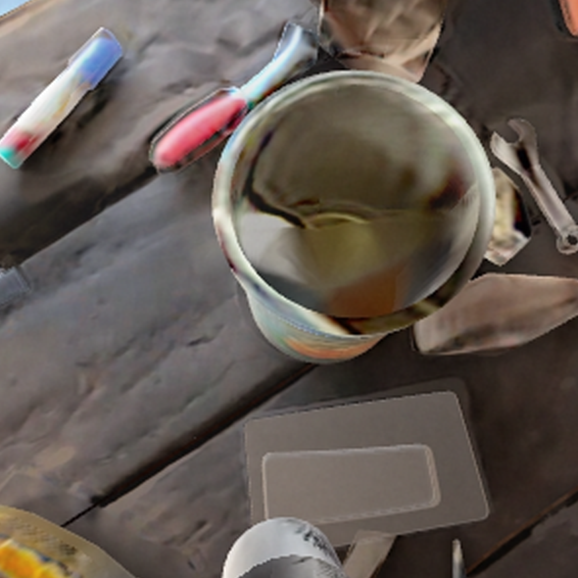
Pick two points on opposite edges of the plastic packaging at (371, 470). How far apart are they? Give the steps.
Actual size ≈ 14.2 cm
Opposite edges: (249, 490), (473, 455)
Size in pixels = √((473 − 249)² + (490 − 455)²) = 227 px
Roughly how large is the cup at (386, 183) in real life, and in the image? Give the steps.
Actual size ≈ 11.1 cm
Opposite edges: (233, 271), (475, 133)
Size in pixels = √((475 − 233)² + (271 − 133)²) = 279 px
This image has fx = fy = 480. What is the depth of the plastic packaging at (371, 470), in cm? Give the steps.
Distance = focal length × actual size ÷ size in pixels = 480 × 14.2 ÷ 227 = 30.0 cm
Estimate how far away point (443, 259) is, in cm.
21.4
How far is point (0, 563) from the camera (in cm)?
23.8
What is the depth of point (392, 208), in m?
0.268
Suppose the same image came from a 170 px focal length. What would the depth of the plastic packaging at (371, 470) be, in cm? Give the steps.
Distance = focal length × actual size ÷ size in pixels = 170 × 14.2 ÷ 227 = 10.6 cm
